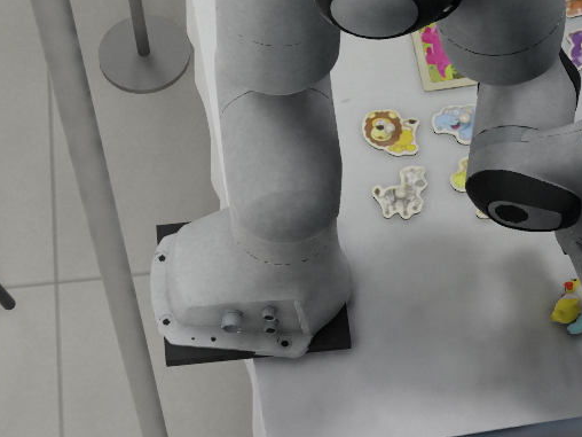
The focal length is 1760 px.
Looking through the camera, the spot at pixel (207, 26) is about 2.2m away.
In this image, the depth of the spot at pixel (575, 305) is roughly 1.9m.
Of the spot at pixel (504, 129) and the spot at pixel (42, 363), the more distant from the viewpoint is the spot at pixel (42, 363).
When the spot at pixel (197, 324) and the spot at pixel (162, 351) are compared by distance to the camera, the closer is the spot at pixel (197, 324).
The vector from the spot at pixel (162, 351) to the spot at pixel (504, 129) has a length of 1.2m.
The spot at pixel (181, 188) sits 2.9m from the camera.
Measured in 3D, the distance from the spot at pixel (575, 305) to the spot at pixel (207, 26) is 0.6m.
